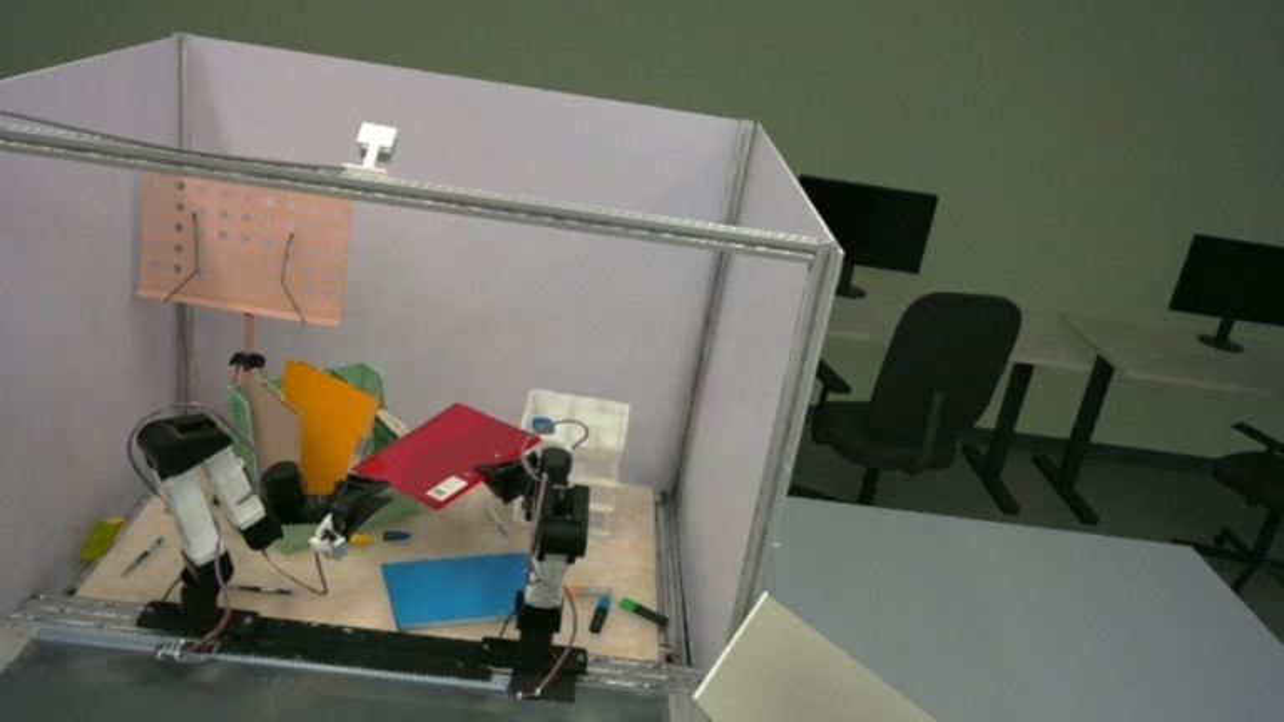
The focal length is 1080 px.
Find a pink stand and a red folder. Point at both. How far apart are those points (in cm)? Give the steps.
Pink stand: pixel (251, 288), depth ≈ 223.3 cm
Red folder: pixel (435, 463), depth ≈ 218.1 cm
Offset in the image plane ≈ 53.0 cm
Depth offset = 223.3 - 218.1 = 5.2 cm
Distance = sqrt(offset in the image plane^2 + depth offset^2) = sqrt(53.0^2 + 5.2^2) = 53.3 cm
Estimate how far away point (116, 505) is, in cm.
232.5
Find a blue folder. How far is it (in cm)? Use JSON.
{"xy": [458, 595], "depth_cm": 214.9}
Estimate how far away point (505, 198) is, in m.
1.411
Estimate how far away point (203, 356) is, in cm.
261.6
